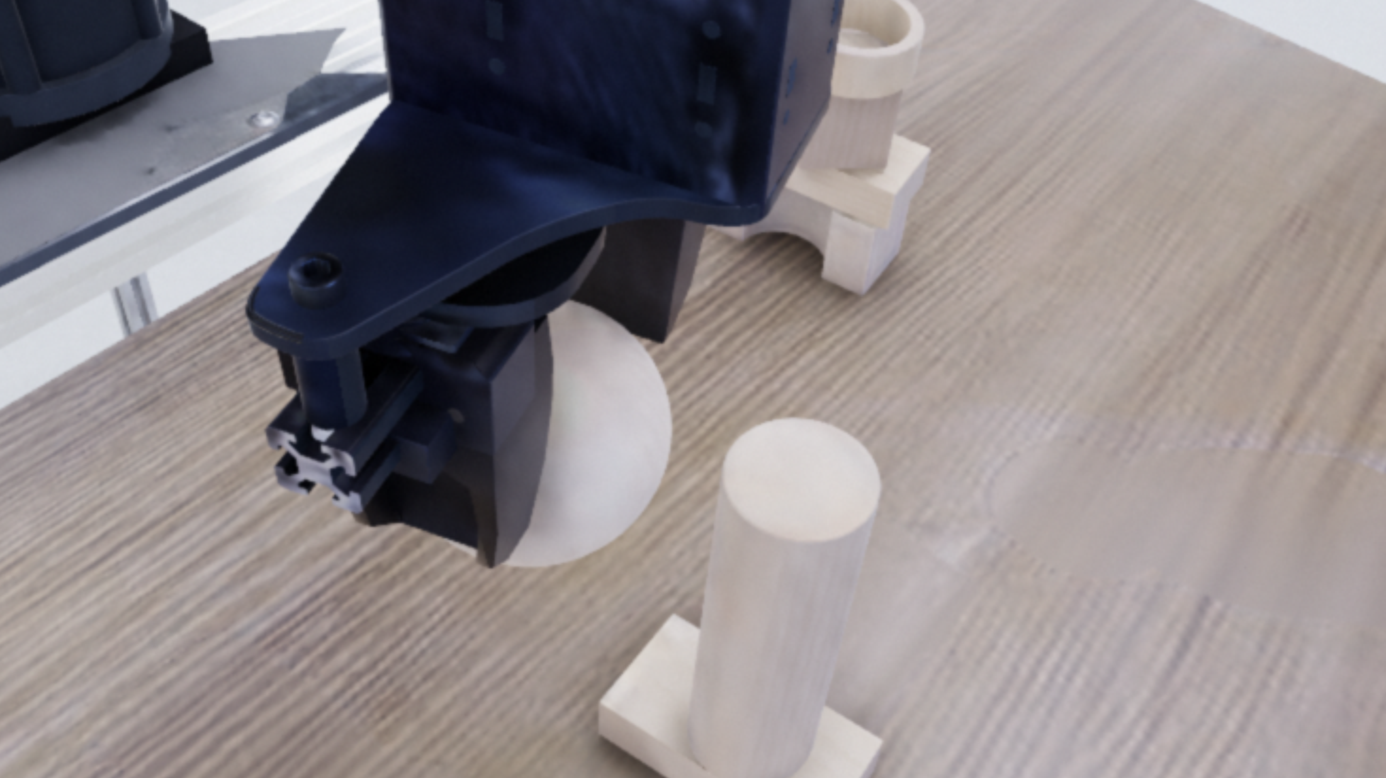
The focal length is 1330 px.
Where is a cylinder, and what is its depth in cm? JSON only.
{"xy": [784, 588], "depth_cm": 24.6}
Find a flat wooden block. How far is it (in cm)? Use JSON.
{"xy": [831, 777], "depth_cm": 30.2}
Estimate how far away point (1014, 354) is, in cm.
43.7
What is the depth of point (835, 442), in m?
0.254
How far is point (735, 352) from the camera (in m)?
0.416
